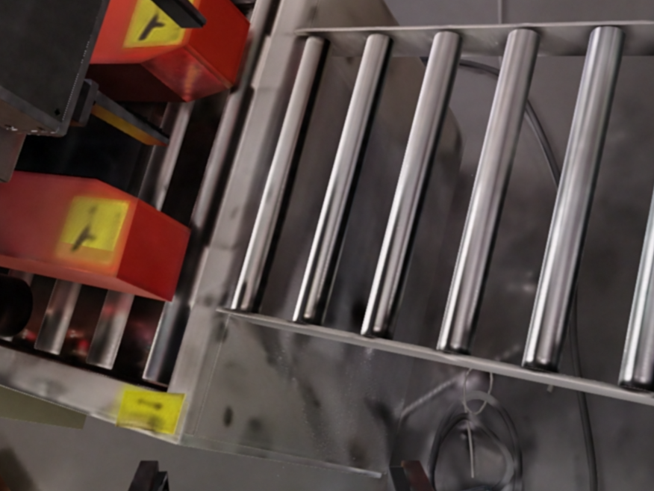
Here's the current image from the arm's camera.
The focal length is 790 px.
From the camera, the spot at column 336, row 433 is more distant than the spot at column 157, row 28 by 22.8 cm.
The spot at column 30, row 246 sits 72.1 cm from the camera.
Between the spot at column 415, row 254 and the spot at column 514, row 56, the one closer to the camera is the spot at column 514, row 56.
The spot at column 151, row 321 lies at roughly 83.6 cm from the camera.
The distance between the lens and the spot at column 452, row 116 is 117.2 cm.
